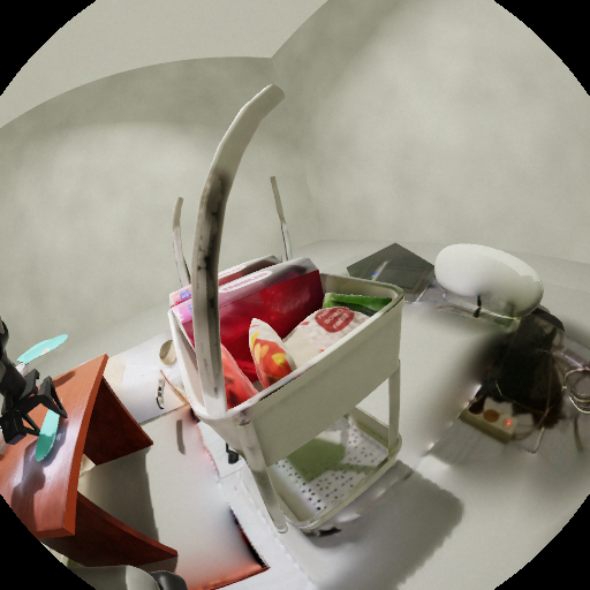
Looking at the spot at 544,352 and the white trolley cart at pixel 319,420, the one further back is the spot at 544,352.
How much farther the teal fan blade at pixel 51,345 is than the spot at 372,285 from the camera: 4.9 inches.
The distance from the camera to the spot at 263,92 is 5.0 inches.
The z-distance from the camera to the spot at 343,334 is 10.8 inches.
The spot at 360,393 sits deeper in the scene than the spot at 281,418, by 2.5 inches.
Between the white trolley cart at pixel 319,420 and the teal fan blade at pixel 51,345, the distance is 28.6 inches.
